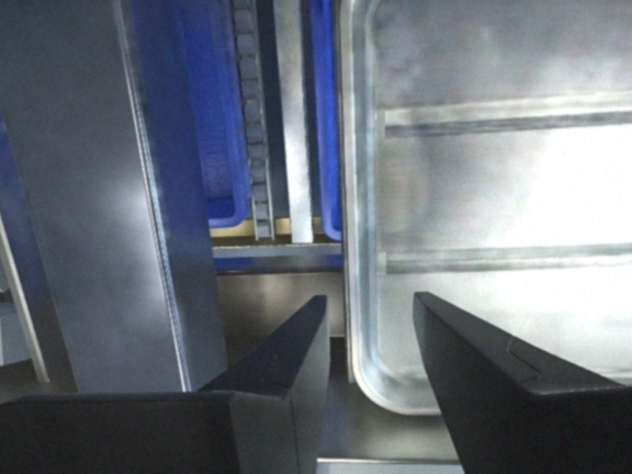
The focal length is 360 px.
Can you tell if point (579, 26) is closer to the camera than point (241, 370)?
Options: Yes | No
No

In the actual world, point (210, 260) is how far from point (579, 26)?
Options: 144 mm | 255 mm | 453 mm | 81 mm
144 mm

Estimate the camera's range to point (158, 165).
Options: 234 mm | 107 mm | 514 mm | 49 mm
107 mm

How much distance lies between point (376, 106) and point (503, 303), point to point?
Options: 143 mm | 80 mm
80 mm

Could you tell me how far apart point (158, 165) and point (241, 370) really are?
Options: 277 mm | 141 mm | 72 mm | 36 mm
72 mm

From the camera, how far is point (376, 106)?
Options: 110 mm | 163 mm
110 mm

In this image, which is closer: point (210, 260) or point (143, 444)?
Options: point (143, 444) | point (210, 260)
point (143, 444)

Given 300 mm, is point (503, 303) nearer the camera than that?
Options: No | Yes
Yes

